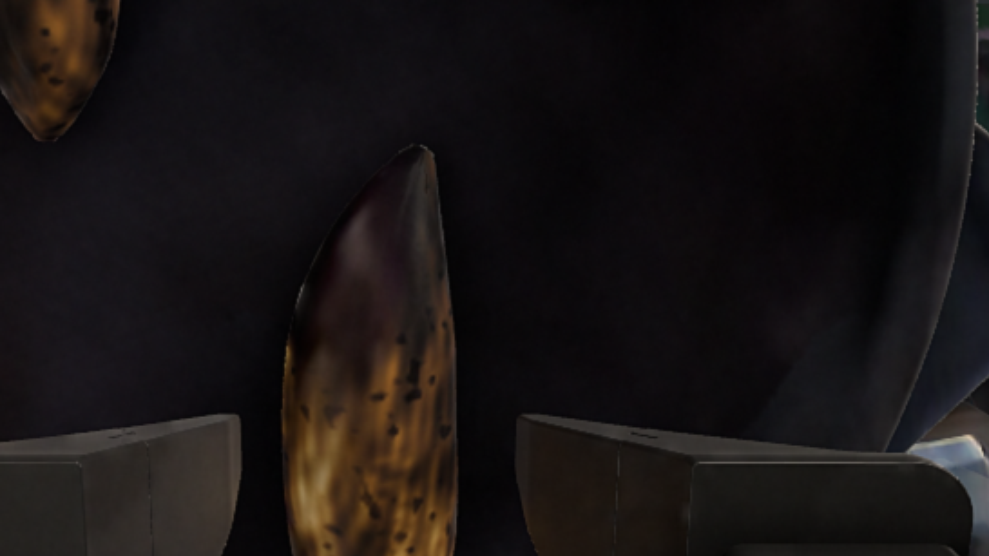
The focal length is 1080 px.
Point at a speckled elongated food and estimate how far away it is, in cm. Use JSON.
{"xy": [390, 232], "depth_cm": 17.5}
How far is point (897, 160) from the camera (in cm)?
18.4
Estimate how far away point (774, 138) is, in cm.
19.3
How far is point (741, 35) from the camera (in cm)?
19.0
